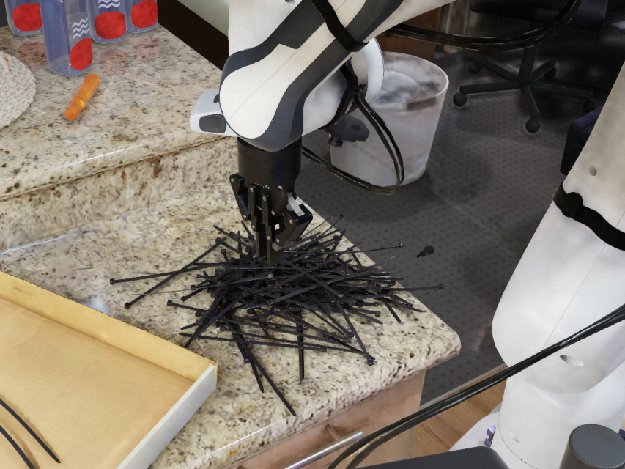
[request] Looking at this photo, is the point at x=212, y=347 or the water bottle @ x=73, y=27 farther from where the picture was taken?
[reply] The water bottle @ x=73, y=27
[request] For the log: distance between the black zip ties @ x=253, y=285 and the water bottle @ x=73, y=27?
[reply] Roughly 53 cm
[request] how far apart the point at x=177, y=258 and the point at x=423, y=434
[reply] Roughly 109 cm
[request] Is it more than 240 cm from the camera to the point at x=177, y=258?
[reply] No
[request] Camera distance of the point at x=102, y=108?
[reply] Roughly 135 cm
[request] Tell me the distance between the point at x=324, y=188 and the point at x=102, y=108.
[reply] Roughly 168 cm
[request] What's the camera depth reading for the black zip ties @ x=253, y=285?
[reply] Roughly 119 cm
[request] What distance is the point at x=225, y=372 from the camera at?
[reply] Roughly 107 cm
